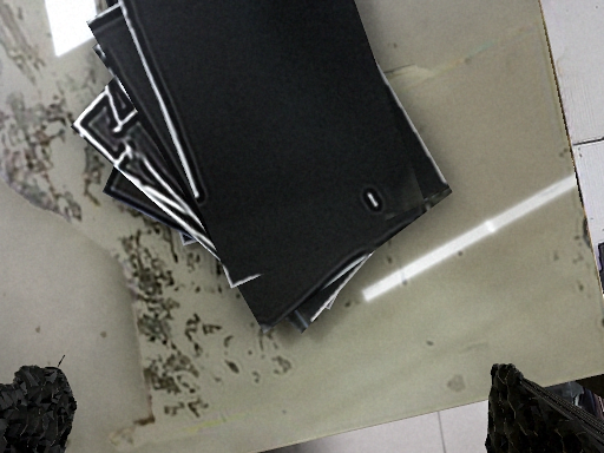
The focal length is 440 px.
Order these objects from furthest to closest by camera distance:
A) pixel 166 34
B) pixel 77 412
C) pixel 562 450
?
1. pixel 77 412
2. pixel 166 34
3. pixel 562 450

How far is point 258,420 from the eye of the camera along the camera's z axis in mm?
178

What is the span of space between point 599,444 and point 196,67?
5.95 inches

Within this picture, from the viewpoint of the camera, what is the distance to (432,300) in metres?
0.18

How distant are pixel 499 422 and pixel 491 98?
124 millimetres

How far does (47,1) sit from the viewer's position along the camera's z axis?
6.58 inches

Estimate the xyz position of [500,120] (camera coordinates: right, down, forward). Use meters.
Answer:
(0.077, -0.041, 0.172)

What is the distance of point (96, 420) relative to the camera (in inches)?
6.97

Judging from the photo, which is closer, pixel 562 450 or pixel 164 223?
pixel 562 450

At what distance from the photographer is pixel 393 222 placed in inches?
6.39

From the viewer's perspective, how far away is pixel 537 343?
0.18 metres

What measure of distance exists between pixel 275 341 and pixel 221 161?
73 mm

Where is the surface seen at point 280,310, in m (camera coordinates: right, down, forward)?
(-0.008, 0.031, 0.165)

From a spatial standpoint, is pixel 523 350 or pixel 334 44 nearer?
pixel 334 44

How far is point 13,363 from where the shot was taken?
0.17 meters

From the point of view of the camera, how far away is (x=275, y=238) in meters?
0.16

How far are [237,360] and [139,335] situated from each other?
4.0 cm
